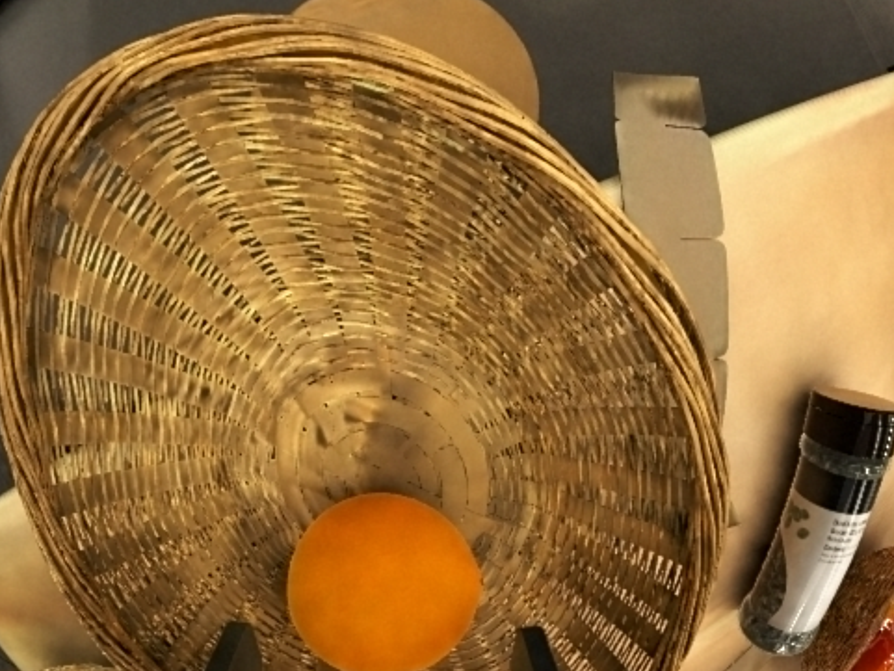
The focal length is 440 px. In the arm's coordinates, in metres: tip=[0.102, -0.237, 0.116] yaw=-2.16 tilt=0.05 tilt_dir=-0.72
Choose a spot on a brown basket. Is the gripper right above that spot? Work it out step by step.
Brown basket: pixel (452, 476)
Spot straight below the gripper: (387, 567)
Offset right in the image ≈ 0.022 m
Offset up in the image ≈ 0.036 m
Image right, in the arm's axes = (cos(yaw), sin(yaw)) = (cos(-2.16), sin(-2.16)) = (-0.556, -0.831)
Image up, in the arm's axes = (-sin(yaw), cos(yaw)) = (0.831, -0.556)
Move = offset right × image right + offset up × image up = 0.022 × (-0.556, -0.831) + 0.036 × (0.831, -0.556) = (0.018, -0.038) m
New position = tip + move = (0.102, -0.237) + (0.018, -0.038) = (0.120, -0.275) m
Length of the move = √(0.018² + (-0.038)²) = 0.042 m
Lined up (within 0.02 m)? 0.042 ≥ 0.02, so no
